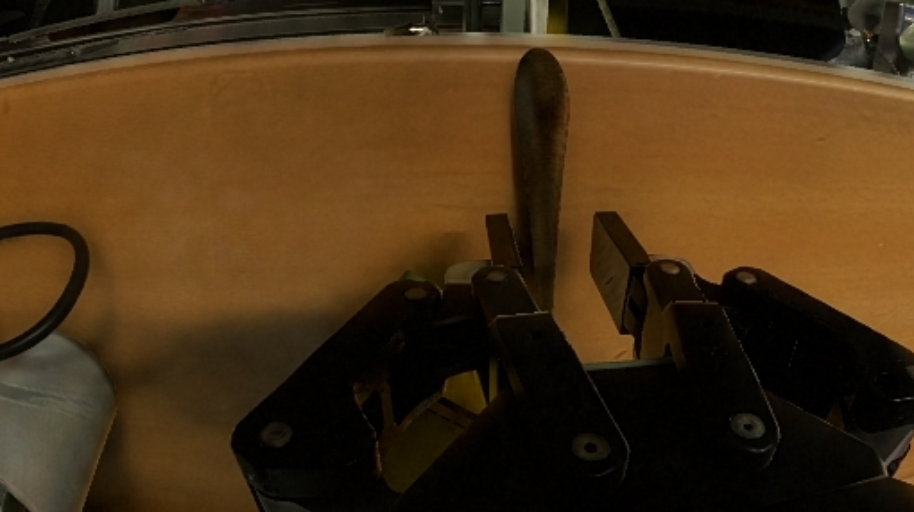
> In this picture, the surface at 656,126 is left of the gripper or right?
right
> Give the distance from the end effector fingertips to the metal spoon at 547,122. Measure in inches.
roughly 1.4in
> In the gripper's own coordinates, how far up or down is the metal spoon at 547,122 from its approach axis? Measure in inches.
1.3in up
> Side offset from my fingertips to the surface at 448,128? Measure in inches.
1.2in left
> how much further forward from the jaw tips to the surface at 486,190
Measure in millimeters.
roughly 18mm
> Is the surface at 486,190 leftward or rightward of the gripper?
left
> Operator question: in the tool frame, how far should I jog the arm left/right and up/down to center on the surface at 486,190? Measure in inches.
0.7in left, 0.4in up
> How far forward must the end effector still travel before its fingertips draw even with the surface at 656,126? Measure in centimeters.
roughly 1.8cm
